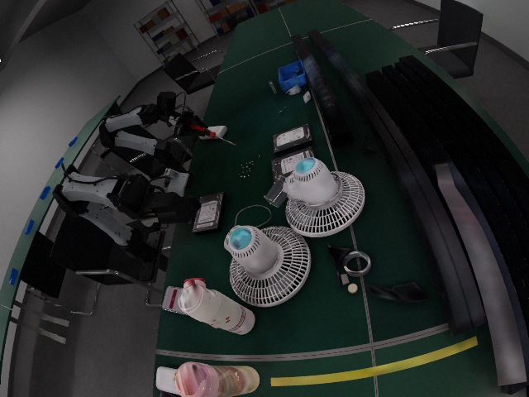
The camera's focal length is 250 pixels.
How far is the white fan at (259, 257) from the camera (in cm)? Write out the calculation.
Real size ≈ 20.8 cm
Opposite edges: (228, 232), (299, 290)
Size in pixels = √((299 - 228)² + (290 - 232)²) = 92 px
Depth = focal length × real size / size in pixels = 250 × 20.8 / 92 = 56.5 cm
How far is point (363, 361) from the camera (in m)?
0.416
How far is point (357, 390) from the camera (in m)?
0.381
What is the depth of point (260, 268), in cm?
55.5
